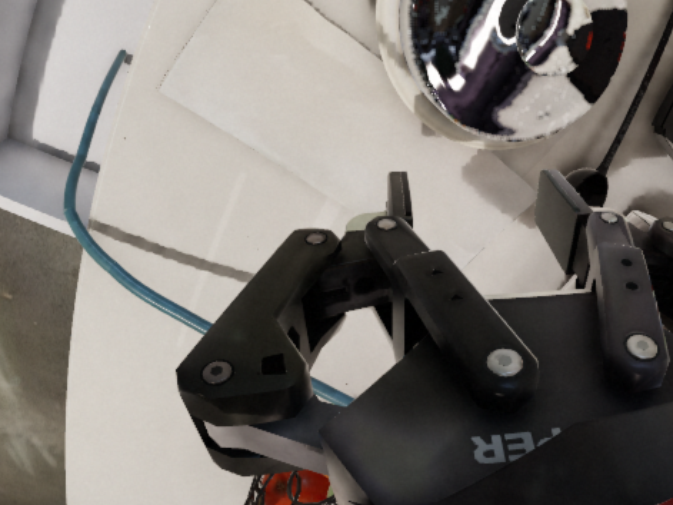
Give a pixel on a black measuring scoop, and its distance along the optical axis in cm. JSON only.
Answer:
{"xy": [589, 186], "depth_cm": 28.0}

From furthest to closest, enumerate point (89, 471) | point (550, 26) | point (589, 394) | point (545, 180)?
point (89, 471)
point (550, 26)
point (545, 180)
point (589, 394)

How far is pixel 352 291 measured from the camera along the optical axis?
119 millimetres

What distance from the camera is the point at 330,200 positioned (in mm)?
271

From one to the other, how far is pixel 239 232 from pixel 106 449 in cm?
30.4

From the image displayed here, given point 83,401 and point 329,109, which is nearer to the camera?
point 329,109

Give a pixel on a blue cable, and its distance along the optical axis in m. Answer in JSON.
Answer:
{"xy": [183, 314], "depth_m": 0.248}

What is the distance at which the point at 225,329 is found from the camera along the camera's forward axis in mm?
87

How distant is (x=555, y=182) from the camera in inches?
5.46

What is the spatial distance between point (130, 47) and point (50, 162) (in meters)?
0.138

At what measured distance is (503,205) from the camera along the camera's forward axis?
0.288m

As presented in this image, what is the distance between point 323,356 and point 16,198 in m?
0.289

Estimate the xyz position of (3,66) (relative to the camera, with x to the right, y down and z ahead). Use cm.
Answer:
(-29.2, -15.0, 30.2)

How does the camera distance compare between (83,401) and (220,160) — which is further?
(83,401)

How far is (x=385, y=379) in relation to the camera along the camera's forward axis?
0.079m

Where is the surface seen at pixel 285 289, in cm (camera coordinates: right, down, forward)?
(-1.1, 0.8, 9.7)

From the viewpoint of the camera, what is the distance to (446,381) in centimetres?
7.5

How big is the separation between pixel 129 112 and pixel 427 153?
17.1 cm

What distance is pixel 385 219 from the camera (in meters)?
0.119
